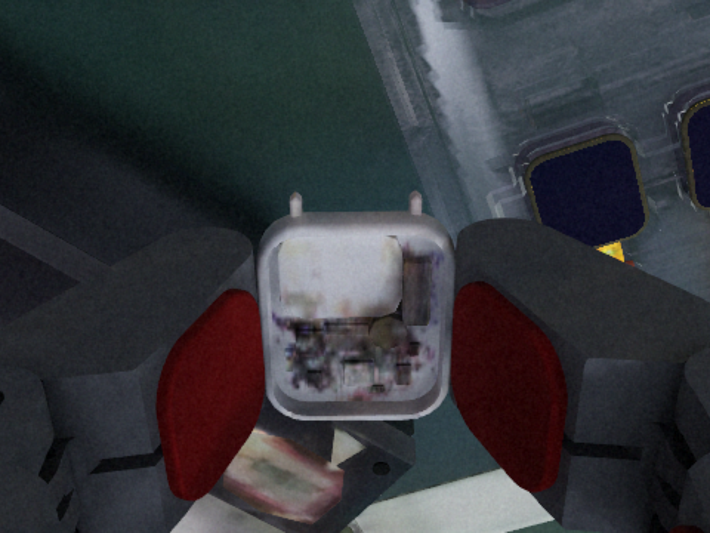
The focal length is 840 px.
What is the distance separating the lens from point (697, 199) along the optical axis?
27.6 centimetres

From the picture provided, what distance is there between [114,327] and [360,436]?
12.4 centimetres

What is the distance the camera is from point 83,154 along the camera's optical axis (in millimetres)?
253

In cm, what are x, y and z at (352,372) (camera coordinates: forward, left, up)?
(16.9, 0.0, -2.1)

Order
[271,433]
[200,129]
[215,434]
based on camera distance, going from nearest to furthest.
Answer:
[215,434], [271,433], [200,129]

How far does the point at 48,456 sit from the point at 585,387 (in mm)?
78

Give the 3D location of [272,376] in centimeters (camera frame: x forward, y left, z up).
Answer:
(16.7, 1.6, -2.2)

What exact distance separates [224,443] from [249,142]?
0.156 metres

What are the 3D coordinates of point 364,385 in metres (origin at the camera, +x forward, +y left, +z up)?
(0.170, -0.002, -0.024)

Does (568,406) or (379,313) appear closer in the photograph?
(568,406)

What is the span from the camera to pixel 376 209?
0.295 m

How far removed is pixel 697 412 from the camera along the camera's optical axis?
0.361 feet

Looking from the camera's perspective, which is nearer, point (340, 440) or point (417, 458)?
point (340, 440)

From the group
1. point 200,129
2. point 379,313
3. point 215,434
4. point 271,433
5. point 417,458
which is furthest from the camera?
point 417,458

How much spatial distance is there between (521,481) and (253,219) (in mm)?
169

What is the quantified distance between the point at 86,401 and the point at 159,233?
13.2cm

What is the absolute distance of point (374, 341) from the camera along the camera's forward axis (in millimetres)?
164

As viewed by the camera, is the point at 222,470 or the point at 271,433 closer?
the point at 222,470

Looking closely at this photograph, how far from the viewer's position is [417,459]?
14.20 inches

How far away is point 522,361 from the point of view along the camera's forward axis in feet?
0.432

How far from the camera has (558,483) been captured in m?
0.135

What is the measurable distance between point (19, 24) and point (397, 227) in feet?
0.563

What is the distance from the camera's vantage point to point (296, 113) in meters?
0.276
